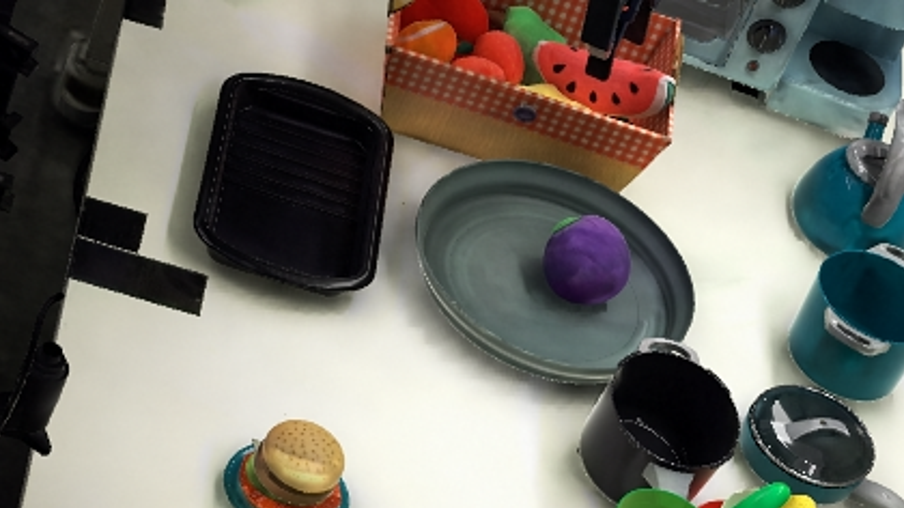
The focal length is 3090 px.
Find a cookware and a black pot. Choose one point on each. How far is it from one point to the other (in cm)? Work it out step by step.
Cookware: pixel (842, 455), depth ≈ 257.7 cm
Black pot: pixel (679, 414), depth ≈ 254.1 cm
Gap in the image plane ≈ 14.1 cm
Depth gap = 257.7 - 254.1 = 3.6 cm
Distance = √(gap in the image plane² + depth gap²) = √(14.1² + 3.6²) = 14.6 cm
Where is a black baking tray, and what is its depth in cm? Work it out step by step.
Pixel: (313, 177)
Edges: (204, 164), (385, 202)
Size in the image = √((385 - 204)² + (202 - 164)²) = 185 px
True size ≈ 15.6 cm
Distance from the camera = focal length × true size / size in the image = 3090 × 15.6 / 185 = 260.6 cm
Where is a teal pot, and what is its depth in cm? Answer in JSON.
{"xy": [836, 332], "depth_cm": 261.9}
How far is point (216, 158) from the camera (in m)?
2.555
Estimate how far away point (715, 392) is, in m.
2.507
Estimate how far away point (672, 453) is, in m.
2.545
